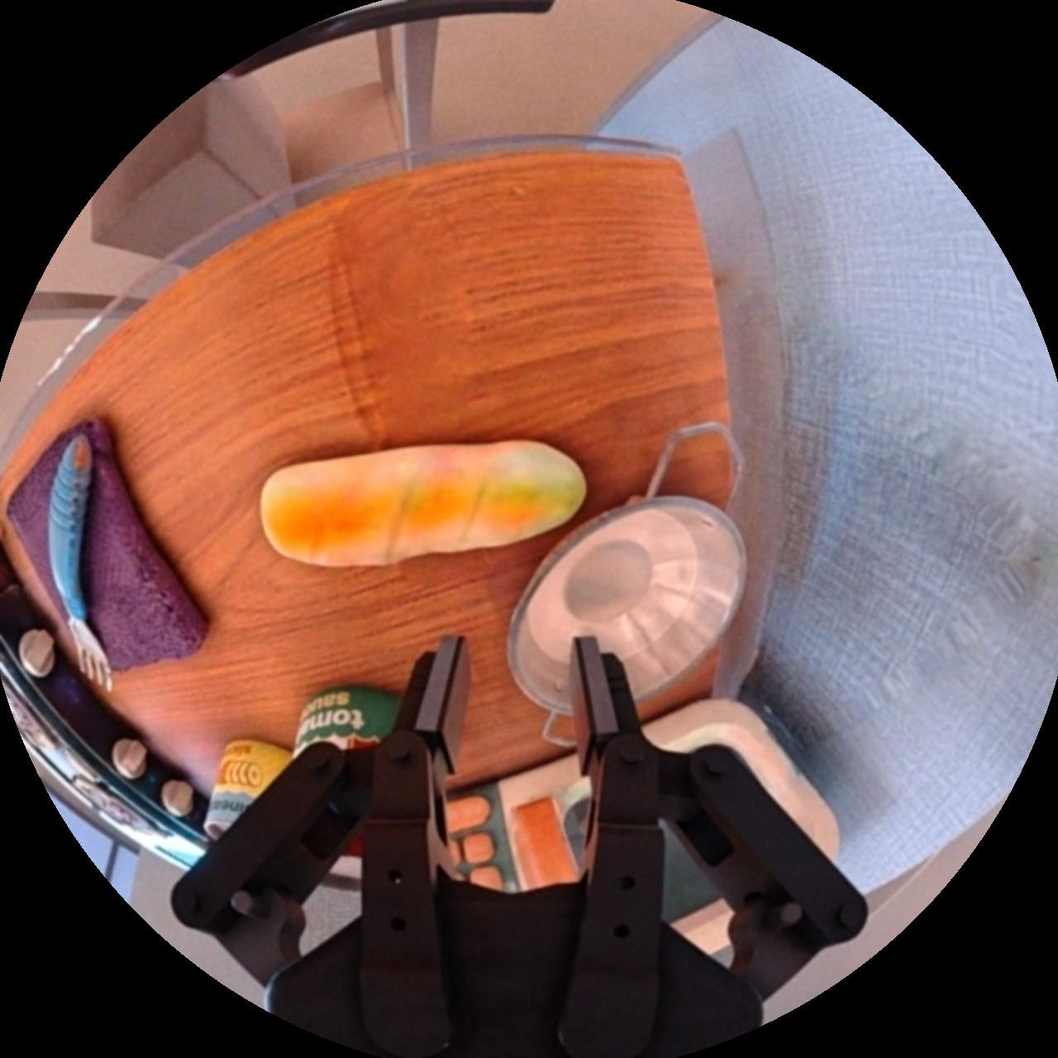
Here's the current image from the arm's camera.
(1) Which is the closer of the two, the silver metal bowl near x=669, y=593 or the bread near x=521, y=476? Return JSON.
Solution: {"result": "bread"}
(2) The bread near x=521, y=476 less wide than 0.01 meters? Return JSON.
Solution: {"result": false}
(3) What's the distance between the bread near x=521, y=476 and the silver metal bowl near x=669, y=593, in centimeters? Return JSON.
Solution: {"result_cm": 9.8}
